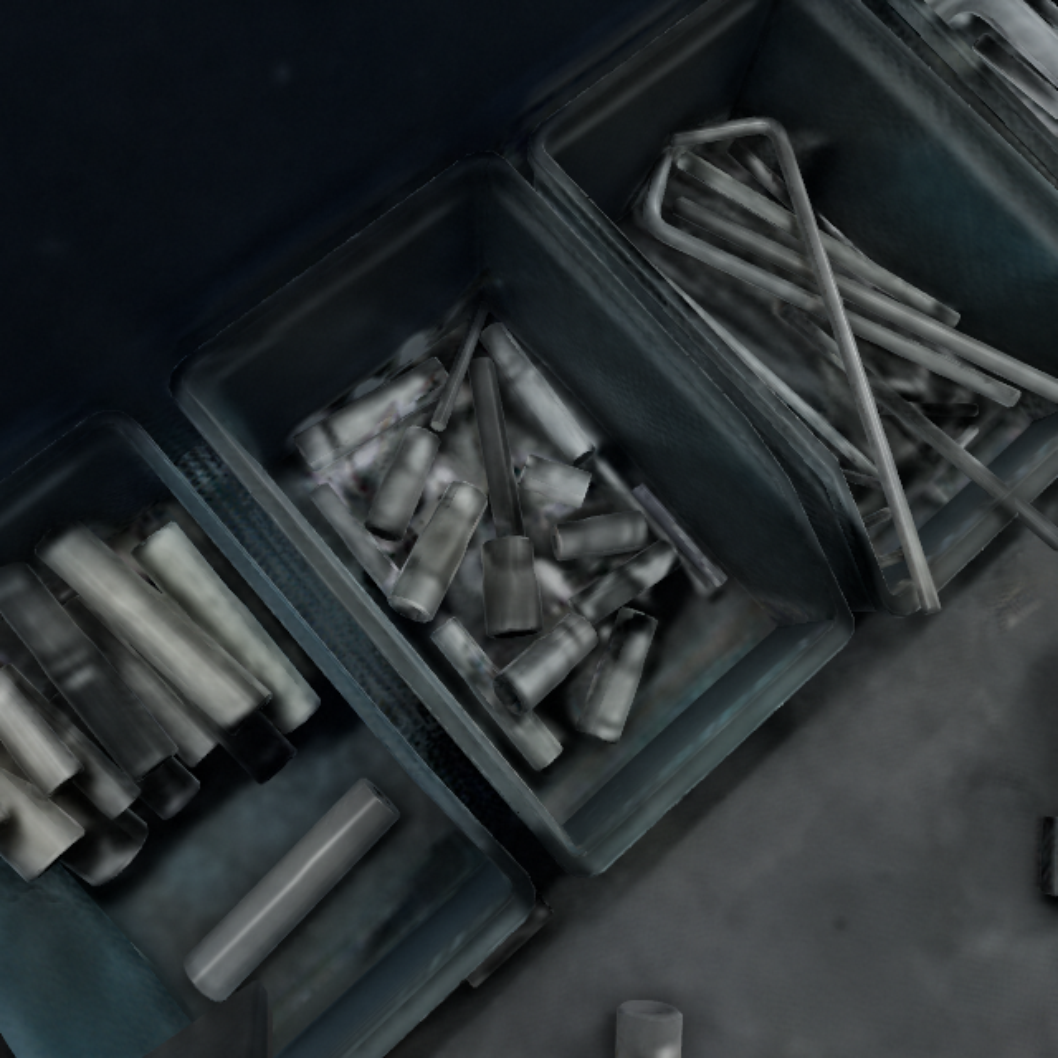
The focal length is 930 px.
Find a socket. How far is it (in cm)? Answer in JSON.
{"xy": [420, 571], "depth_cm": 31.0}
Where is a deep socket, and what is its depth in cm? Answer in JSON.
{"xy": [255, 916], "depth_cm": 30.1}
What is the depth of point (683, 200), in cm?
35.9
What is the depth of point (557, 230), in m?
0.28
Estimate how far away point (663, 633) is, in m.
0.34
